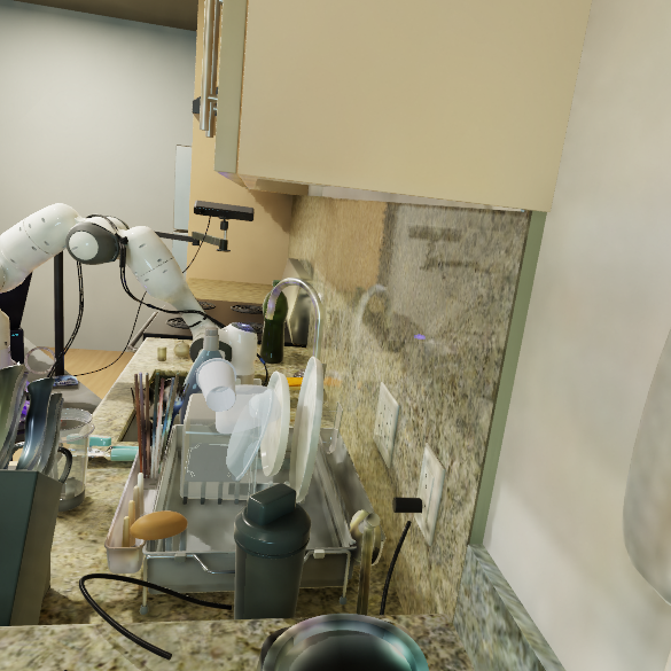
Prompt: Taking 20 inches as the threshold, is the knife at column 38, row 399 beyond it from the camera?
Response: yep

Prompt: What's the depth to the large white plate at column 298, row 476? [inches] Use a full sentence.
Response: The range from the camera to the large white plate at column 298, row 476 is 39.5 inches.

Prompt: What depth does the camera see the dark shaker bottle at column 263, row 559 at? [inches] Use a full sentence.
Response: The dark shaker bottle at column 263, row 559 sits 24.5 inches from the camera.

